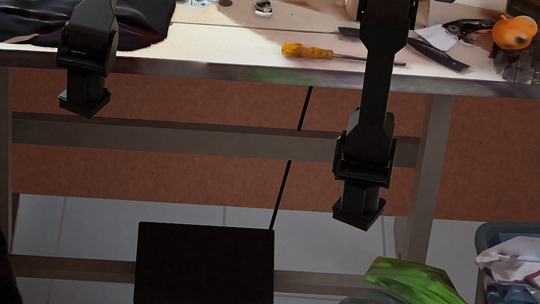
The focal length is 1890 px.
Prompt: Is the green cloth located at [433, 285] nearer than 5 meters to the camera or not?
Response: Yep.

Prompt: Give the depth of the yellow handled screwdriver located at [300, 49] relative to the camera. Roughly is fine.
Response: Around 3.2 meters.

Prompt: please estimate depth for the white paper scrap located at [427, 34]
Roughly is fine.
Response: About 3.3 meters.

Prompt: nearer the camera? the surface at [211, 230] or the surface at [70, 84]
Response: Closer: the surface at [70, 84]

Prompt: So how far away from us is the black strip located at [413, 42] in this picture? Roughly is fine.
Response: Estimated at 3.3 meters.

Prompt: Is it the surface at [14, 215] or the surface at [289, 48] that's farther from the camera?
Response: The surface at [14, 215] is farther.

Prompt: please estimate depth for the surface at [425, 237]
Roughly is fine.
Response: About 3.8 meters from the camera.

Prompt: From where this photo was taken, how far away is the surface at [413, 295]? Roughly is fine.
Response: The depth is 3.5 meters.

